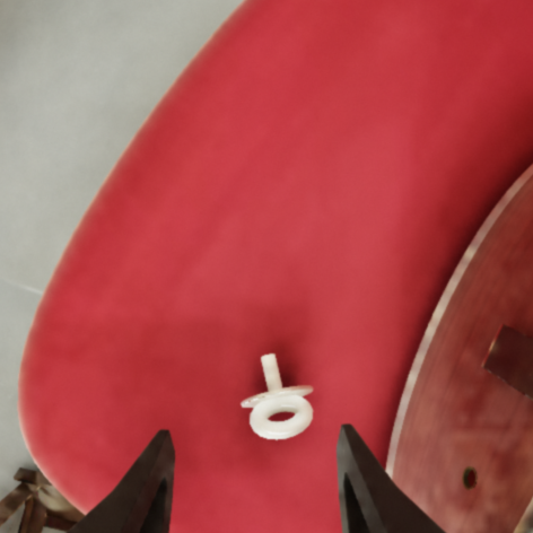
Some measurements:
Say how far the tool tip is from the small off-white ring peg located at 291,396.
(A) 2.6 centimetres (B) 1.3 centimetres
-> A
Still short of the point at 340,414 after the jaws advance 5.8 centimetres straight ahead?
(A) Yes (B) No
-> B
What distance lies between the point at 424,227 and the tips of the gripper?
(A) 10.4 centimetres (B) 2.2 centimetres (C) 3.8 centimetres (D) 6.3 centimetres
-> A
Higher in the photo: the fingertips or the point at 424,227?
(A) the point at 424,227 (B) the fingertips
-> A
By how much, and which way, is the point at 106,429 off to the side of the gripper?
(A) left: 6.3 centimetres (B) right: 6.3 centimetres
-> A
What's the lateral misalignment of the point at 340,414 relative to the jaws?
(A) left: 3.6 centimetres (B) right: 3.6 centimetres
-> B
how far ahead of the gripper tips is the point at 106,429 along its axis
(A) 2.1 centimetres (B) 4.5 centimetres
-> A
